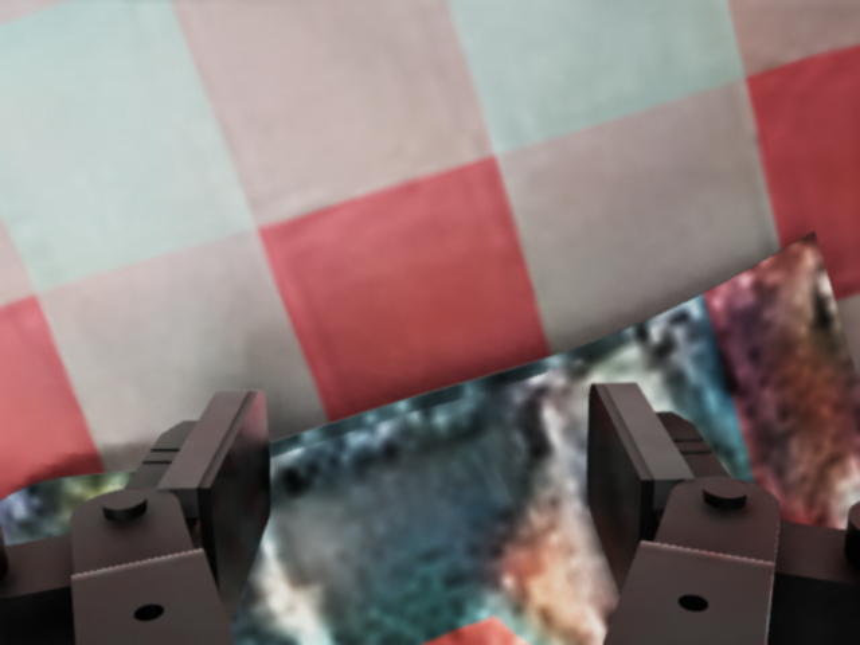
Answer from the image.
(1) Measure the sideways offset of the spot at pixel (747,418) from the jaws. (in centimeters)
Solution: Right 5.4 centimeters
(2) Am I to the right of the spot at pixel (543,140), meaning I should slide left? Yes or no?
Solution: No
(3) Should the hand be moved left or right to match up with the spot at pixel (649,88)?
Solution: Right
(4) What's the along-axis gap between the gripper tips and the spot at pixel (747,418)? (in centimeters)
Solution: ~1.0 centimeters
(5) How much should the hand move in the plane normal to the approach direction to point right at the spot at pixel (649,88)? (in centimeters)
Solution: Right 3.5 centimeters; up 5.5 centimeters
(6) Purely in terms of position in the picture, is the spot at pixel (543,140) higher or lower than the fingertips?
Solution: Higher
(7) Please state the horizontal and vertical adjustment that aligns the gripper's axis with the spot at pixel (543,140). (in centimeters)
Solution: Right 1.8 centimeters; up 4.7 centimeters
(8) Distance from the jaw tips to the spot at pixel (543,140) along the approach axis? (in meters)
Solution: ~0.017 meters
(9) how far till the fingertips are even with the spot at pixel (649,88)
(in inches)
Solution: ~0.6 inches
